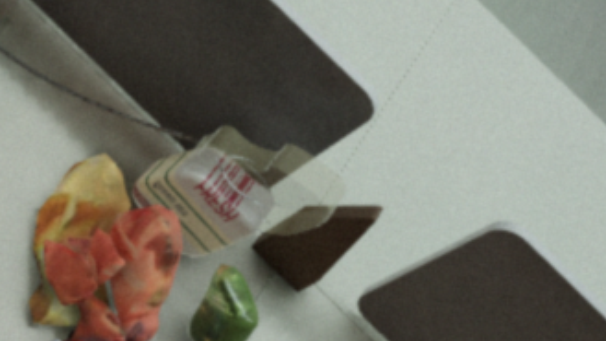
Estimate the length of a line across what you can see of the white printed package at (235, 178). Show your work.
Real span ≈ 14.1 cm
Endpoints: (223, 125), (249, 235)
Apparent span = √((249 - 223)² + (235 - 125)²) = 113 px
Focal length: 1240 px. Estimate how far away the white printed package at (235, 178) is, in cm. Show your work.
Depth = focal length × real span / apparent span = 1240 × 14.1 / 113 = 154.7 cm
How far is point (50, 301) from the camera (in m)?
1.506
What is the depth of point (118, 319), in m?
1.500
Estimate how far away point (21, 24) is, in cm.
170.8
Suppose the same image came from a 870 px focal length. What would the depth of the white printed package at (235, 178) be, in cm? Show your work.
Depth = focal length × real span / apparent span = 870 × 14.1 / 113 = 108.6 cm
